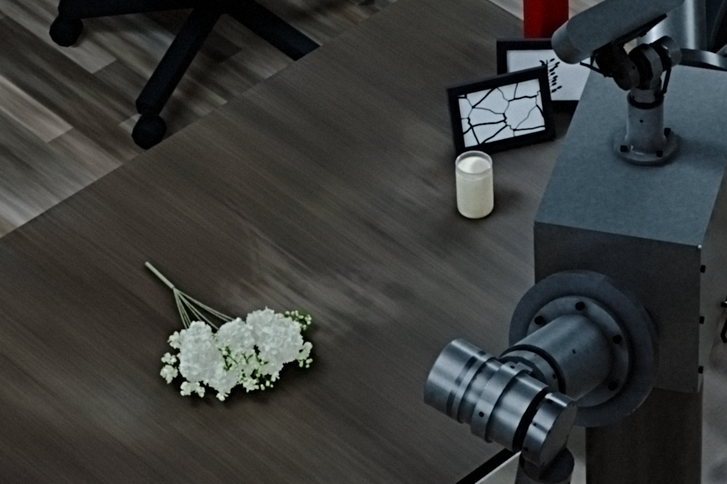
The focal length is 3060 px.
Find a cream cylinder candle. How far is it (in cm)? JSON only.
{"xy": [471, 190], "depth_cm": 428.8}
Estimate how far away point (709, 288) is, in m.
3.279
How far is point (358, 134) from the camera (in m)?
4.480
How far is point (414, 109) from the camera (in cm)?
452.0
